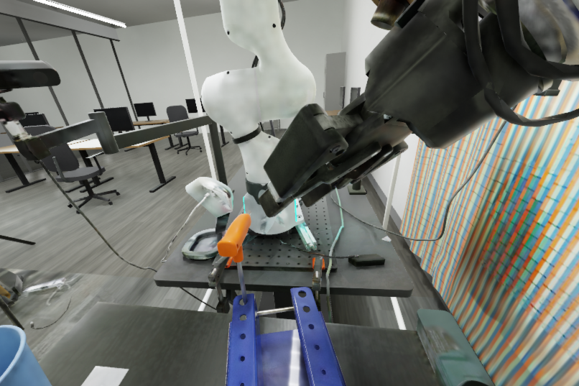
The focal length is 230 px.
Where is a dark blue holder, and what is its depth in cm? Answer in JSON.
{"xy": [308, 362], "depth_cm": 20.2}
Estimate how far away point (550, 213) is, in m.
0.695
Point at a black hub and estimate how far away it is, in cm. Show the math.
Pixel: (373, 262)
Edges: (348, 261), (384, 259)
Apparent span = sqrt((384 - 348)^2 + (261 - 259)^2) = 36 px
Actual span: about 8.0 cm
Distance = focal length * actual span / apparent span = 230 * 8.0 / 36 = 51.1 cm
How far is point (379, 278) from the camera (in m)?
0.496
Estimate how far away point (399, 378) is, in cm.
25.6
